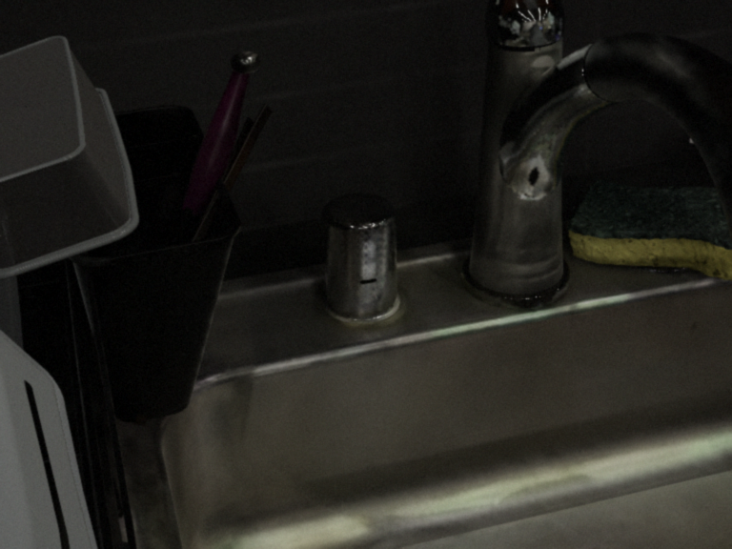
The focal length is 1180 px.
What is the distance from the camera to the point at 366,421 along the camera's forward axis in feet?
2.30

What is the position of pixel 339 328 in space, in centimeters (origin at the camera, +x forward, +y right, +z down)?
(69.2, -1.5, 3.2)

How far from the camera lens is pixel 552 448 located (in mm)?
755

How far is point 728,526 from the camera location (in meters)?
0.73

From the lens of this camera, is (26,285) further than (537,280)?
No

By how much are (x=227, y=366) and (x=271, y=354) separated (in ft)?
0.09

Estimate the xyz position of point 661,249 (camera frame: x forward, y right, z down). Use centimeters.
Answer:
(73.0, 18.4, -1.6)

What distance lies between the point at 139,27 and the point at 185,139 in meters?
0.15

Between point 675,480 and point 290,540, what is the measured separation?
9.93 inches

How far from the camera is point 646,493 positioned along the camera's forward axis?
75.4 cm

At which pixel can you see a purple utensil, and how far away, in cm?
(204, 171), 55.1 cm

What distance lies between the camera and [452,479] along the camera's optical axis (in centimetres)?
74.3

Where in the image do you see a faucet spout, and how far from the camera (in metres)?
(560, 100), 0.596 metres

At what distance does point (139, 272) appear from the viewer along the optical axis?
50.6 cm

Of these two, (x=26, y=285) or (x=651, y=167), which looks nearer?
(x=26, y=285)

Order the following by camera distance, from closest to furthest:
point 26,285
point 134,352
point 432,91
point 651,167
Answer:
point 134,352, point 26,285, point 432,91, point 651,167

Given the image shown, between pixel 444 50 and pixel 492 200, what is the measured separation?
0.14 meters

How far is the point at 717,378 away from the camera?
30.18 inches

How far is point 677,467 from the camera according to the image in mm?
771
